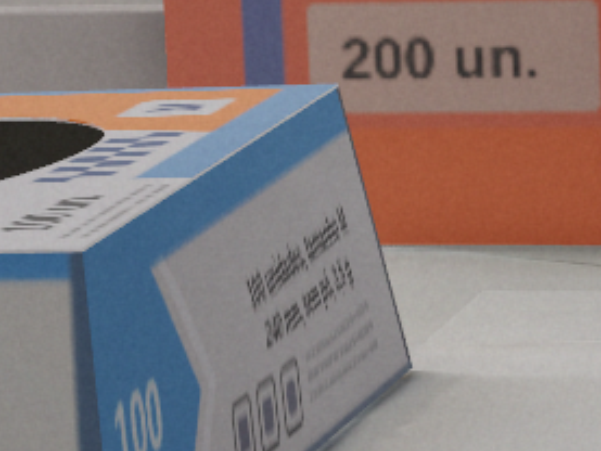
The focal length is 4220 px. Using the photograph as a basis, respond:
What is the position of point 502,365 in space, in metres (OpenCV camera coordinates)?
(0.039, 0.027, 0.821)

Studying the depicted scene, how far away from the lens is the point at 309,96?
795mm

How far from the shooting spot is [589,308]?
89.4cm

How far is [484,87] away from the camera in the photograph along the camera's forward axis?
38.96 inches

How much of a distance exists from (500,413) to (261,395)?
0.077 m

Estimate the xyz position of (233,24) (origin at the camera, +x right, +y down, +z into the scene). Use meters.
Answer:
(-0.016, -0.048, 1.005)

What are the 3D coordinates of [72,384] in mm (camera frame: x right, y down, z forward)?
(-34, 24, 625)

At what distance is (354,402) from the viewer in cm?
77.2

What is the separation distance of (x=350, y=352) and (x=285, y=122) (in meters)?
0.044

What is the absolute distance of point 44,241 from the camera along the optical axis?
0.630 metres

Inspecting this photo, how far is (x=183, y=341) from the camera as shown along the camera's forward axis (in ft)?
2.194

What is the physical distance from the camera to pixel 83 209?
2.171 feet

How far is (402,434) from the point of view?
2.494ft

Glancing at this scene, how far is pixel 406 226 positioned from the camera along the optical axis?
1.000 meters
